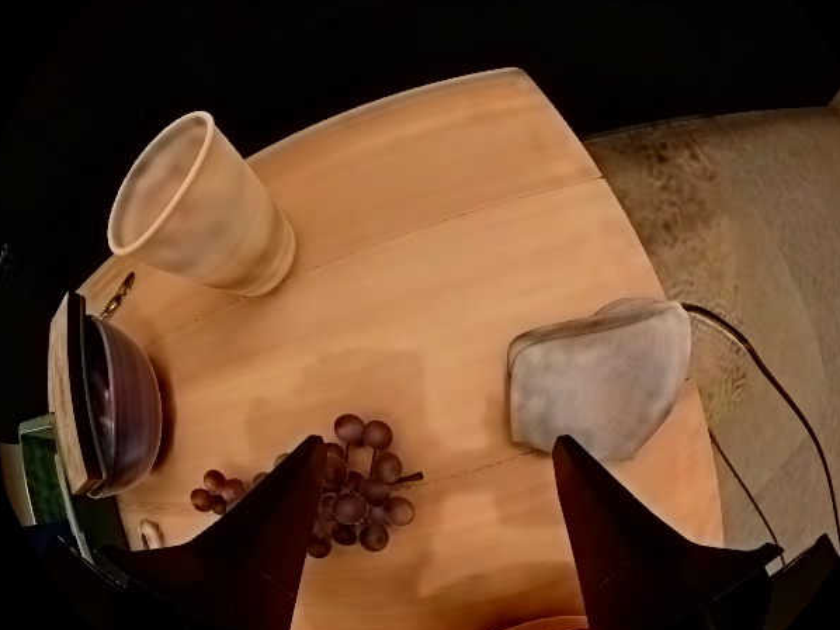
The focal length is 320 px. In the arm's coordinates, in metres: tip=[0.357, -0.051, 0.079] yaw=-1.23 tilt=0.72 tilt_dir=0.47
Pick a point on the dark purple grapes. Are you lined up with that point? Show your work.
Dark purple grapes: at (389, 468)
Where the gripper would land, going straight down: (454, 427)
Gap right in the image ≈ -0.031 m
Gap up in the image ≈ -0.020 m
Image right, in the arm's axes = (cos(yaw), sin(yaw)) = (cos(-1.23), sin(-1.23)) = (0.334, -0.942)
Image up, in the arm's axes = (-sin(yaw), cos(yaw)) = (0.942, 0.334)
Move = gap right * image right + gap up * image up = -0.031 * (0.334, -0.942) + (-0.020) * (0.942, 0.334) = (-0.029, 0.023) m
Goal = tip + move = (0.357, -0.051) + (-0.029, 0.023) = (0.328, -0.028) m
Length of the move = sqrt((-0.029)^2 + 0.023^2) = 0.037 m
Lined up (within 0.02 m)? 0.037 >= 0.02, so no
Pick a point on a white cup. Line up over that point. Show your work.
White cup: at (201, 224)
Where the gripper would land, going straight down: (454, 427)
Gap right in the image ≈ -0.108 m
Gap up in the image ≈ 0.087 m
Image right, in the arm's axes = (cos(yaw), sin(yaw)) = (cos(-1.23), sin(-1.23)) = (0.334, -0.942)
Image up, in the arm's axes = (-sin(yaw), cos(yaw)) = (0.942, 0.334)
Move = gap right * image right + gap up * image up = -0.108 * (0.334, -0.942) + 0.087 * (0.942, 0.334) = (0.046, 0.131) m
Goal = tip + move = (0.357, -0.051) + (0.046, 0.131) = (0.403, 0.080) m
Length of the move = sqrt(0.046^2 + 0.131^2) = 0.139 m
Lined up before the move (within 0.02 m)? 0.139 >= 0.02, so no
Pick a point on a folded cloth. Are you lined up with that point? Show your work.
Folded cloth: at (555, 369)
Where the gripper would land, going straight down: (454, 427)
Gap right in the image ≈ 0.052 m
Gap up in the image ≈ 0.030 m
Image right, in the arm's axes = (cos(yaw), sin(yaw)) = (cos(-1.23), sin(-1.23)) = (0.334, -0.942)
Image up, in the arm's axes = (-sin(yaw), cos(yaw)) = (0.942, 0.334)
Move = gap right * image right + gap up * image up = 0.052 * (0.334, -0.942) + 0.030 * (0.942, 0.334) = (0.046, -0.039) m
Goal = tip + move = (0.357, -0.051) + (0.046, -0.039) = (0.403, -0.090) m
Length of the move = sqrt(0.046^2 + (-0.039)^2) = 0.060 m
Lined up (within 0.02 m)? 0.060 >= 0.02, so no
